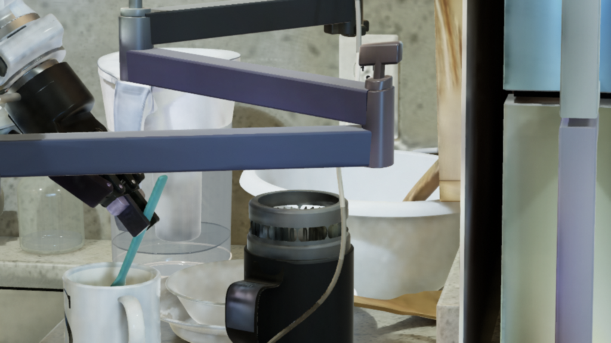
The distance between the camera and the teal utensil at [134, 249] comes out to 185 cm.
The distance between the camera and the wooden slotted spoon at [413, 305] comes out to 207 cm.
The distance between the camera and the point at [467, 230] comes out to 168 cm.
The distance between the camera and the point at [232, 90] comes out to 134 cm.
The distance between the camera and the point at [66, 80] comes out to 184 cm.
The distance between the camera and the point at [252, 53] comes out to 235 cm.
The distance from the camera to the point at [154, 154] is 124 cm.
